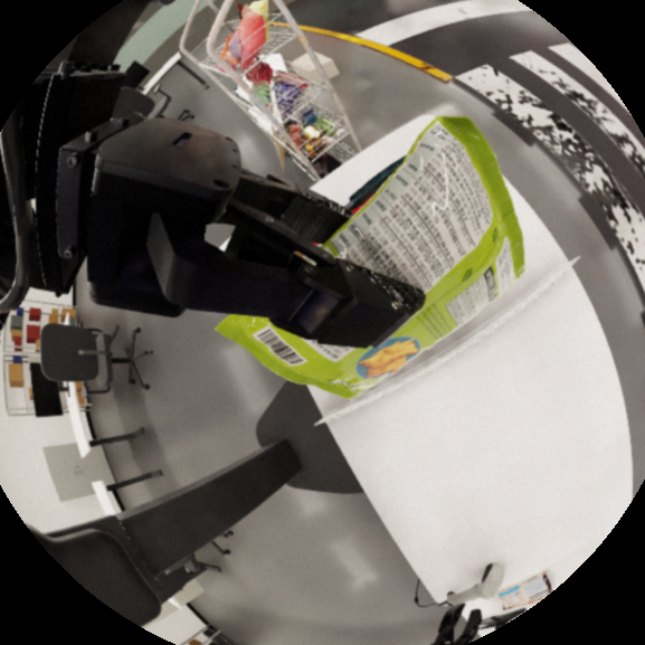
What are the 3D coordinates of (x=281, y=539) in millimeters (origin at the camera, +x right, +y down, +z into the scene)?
(-301, 1627, 1382)

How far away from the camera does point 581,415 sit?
28.4 cm

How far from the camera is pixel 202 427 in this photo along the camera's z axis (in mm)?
1690

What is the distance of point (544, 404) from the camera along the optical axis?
32.7cm

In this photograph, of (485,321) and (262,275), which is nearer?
(262,275)

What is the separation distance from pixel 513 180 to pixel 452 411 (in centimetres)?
131.9

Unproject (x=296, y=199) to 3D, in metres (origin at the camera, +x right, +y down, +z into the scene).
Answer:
(-0.015, -0.070, 0.132)

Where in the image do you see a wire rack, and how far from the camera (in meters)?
(256, 97), 0.558 meters

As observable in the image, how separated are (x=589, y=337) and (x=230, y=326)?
59.5 centimetres

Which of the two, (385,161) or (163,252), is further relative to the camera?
(385,161)

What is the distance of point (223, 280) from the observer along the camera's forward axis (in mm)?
68

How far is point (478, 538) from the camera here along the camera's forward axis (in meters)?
0.339

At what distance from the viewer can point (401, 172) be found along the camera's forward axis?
11.6 cm

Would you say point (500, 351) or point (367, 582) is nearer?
point (500, 351)

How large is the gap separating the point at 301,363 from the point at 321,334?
84 millimetres

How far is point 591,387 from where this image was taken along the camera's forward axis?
0.279 meters

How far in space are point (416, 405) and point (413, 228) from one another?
395 millimetres

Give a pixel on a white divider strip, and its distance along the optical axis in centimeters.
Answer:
(359, 399), 47.5 centimeters

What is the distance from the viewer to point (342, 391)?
0.263 m
